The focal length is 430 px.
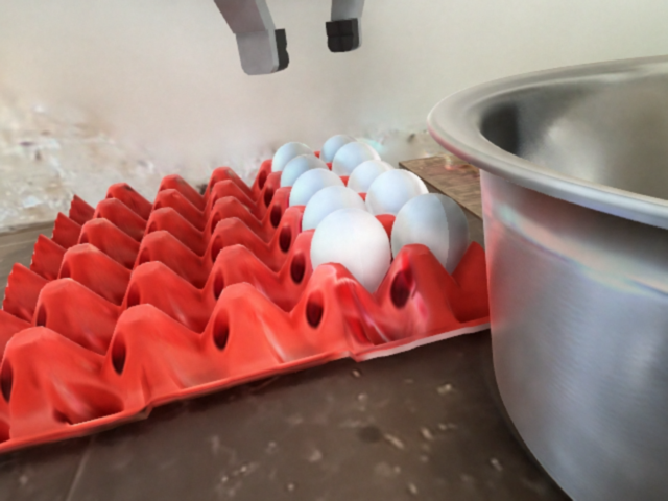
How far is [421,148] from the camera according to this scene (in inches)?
20.75

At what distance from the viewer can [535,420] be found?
0.150 metres

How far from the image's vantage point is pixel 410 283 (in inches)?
8.70

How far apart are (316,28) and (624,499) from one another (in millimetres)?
451

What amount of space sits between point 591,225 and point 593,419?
0.059 metres

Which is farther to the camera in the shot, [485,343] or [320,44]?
[320,44]

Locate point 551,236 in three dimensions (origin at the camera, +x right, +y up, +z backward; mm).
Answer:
(55, 4, -110)

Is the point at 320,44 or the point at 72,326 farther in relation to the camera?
the point at 320,44

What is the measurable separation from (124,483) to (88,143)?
1.238 feet

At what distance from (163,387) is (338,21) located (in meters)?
0.227

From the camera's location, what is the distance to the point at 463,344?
0.229m

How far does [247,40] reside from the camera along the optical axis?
0.637ft

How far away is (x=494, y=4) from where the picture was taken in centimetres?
47.4

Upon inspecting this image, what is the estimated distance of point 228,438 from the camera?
0.627 feet

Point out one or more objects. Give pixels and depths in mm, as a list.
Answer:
- white egg (370,240): 223 mm
- red egg tray (123,270): 284 mm

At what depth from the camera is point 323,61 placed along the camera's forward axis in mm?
461

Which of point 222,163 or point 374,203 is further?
point 222,163

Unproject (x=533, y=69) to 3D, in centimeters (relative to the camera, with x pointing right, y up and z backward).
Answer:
(23.7, 21.5, -51.5)
